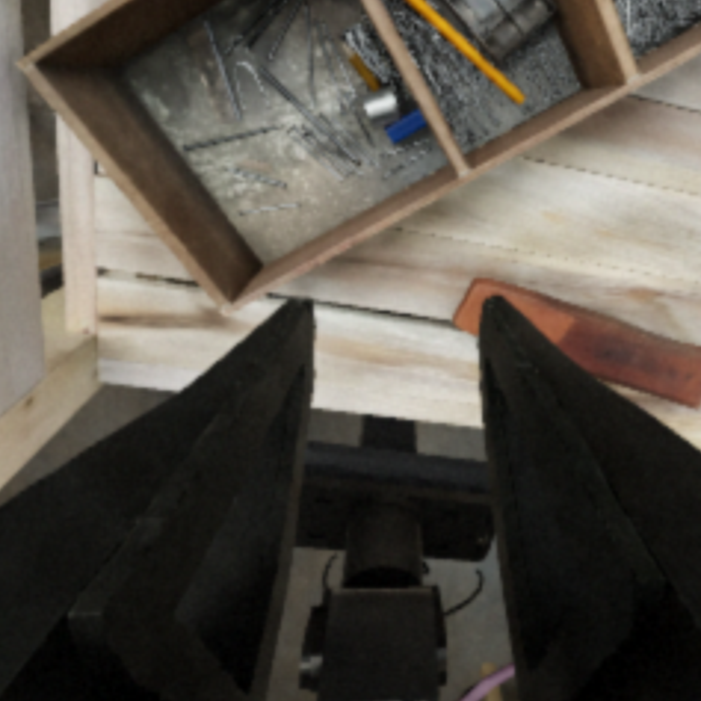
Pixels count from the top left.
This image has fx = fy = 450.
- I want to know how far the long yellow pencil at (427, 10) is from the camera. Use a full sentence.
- Seen from the camera, the long yellow pencil at (427, 10) lies at a depth of 22.5 cm.
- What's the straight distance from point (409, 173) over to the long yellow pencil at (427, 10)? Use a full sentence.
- Taking depth into account, point (409, 173) and the long yellow pencil at (427, 10) are 10.5 cm apart.
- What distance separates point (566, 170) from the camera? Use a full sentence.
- Along the camera's viewing axis, point (566, 170) is 28.0 cm out.
